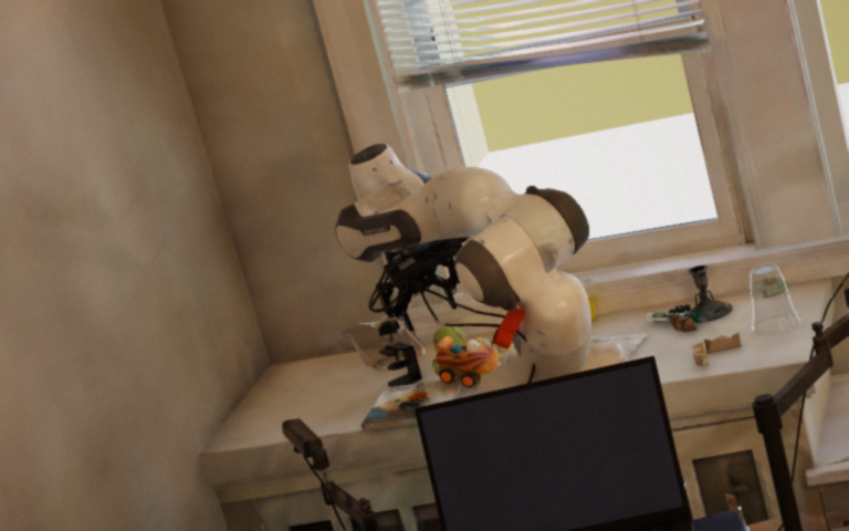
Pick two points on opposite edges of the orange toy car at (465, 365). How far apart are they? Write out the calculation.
Real span ≈ 8.2 cm
Opposite edges: (462, 383), (470, 340)
Span in the image = √((470 - 462)² + (383 - 340)²) = 44 px
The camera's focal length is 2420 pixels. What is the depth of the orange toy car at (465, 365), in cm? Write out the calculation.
Distance from the camera = focal length · real span / span in the image = 2420 · 8.2 / 44 = 451.0 cm
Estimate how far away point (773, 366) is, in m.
4.18
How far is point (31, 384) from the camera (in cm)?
391.6
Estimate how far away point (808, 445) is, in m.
4.24
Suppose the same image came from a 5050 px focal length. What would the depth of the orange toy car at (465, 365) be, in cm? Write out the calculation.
Distance from the camera = focal length · real span / span in the image = 5050 · 8.2 / 44 = 941.1 cm
